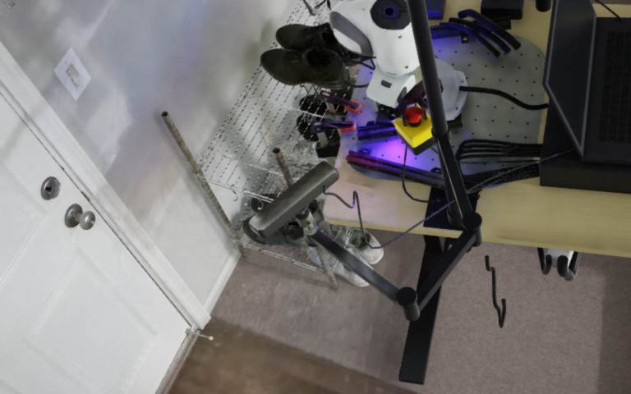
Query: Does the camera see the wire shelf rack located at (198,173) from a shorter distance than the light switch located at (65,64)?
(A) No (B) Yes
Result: A
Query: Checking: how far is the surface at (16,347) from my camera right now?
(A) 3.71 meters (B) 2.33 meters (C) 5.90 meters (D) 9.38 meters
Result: B
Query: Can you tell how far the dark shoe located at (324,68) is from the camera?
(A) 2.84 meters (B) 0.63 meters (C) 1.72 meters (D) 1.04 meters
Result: A
